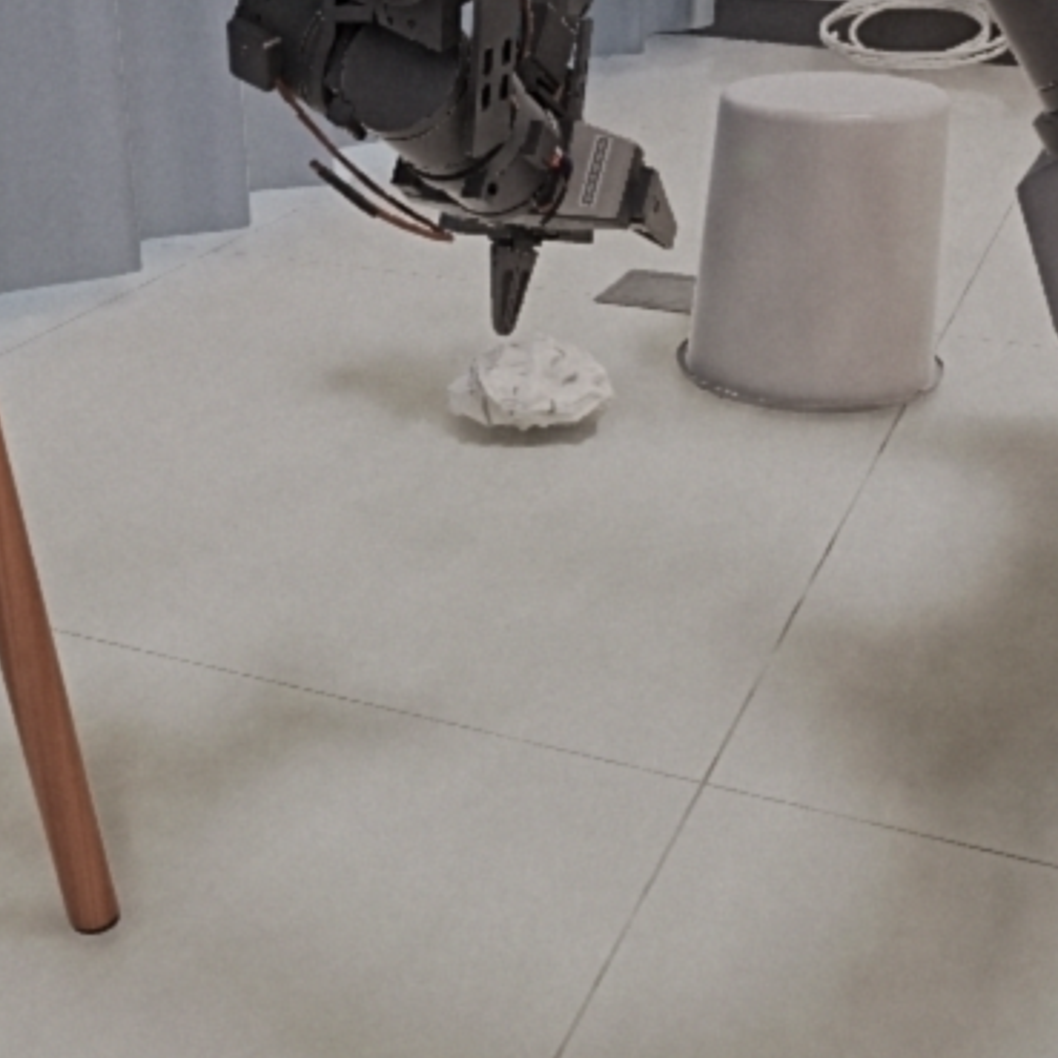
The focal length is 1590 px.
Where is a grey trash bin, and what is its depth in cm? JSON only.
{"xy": [815, 256], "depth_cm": 127.5}
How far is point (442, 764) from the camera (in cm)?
87.4
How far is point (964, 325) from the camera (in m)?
1.514
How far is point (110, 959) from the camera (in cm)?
73.7
